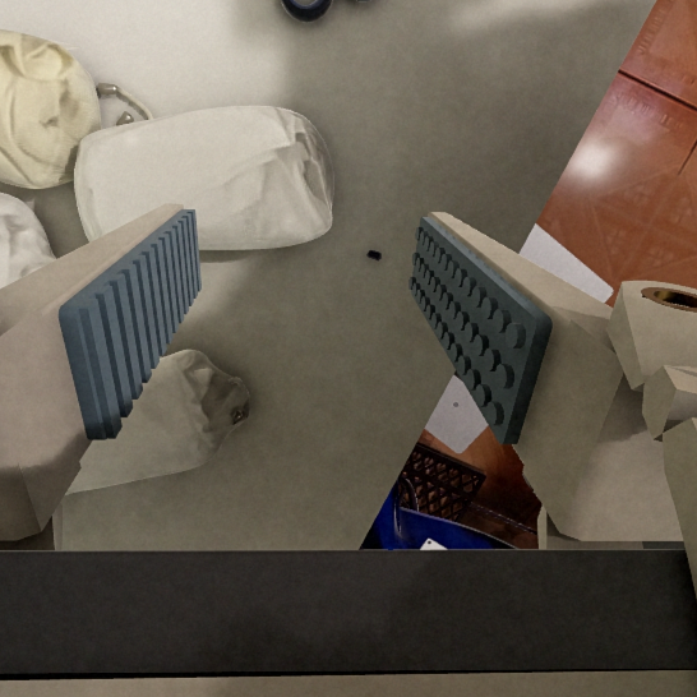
- forward gap from the jaw tips along the gripper's pointing direction to the spot at column 466, row 127: 0.256 m
- hand move to the spot at column 158, row 488: Left 0.140 m, down 0.290 m and forward 0.197 m
- vertical error from the gripper axis to the spot at column 466, row 127, wrist view: Up 0.019 m
- the spot at column 466, row 127 horizontal side vs hand: Right
